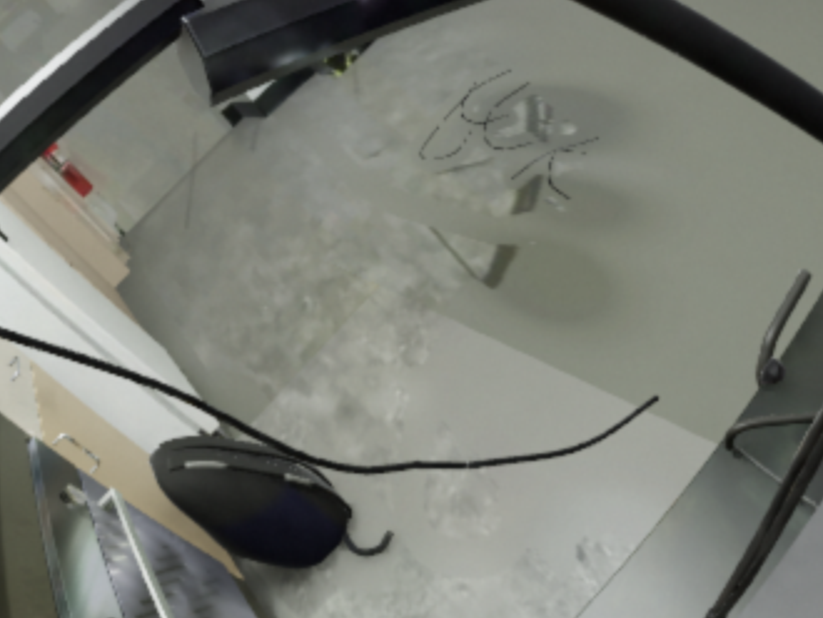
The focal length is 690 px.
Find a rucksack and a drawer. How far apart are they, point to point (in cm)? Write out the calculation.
Rucksack: at (218, 492), depth ~ 137.9 cm
Drawer: at (6, 375), depth ~ 134.7 cm
Gap in the image plane ~ 52.5 cm
Depth gap = 137.9 - 134.7 = 3.2 cm
Straight-line distance = sqrt(gap in the image plane**2 + depth gap**2) = sqrt(52.5**2 + 3.2**2) = 52.6 cm
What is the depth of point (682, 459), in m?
1.204
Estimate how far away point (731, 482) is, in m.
0.346
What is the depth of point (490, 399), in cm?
161.4
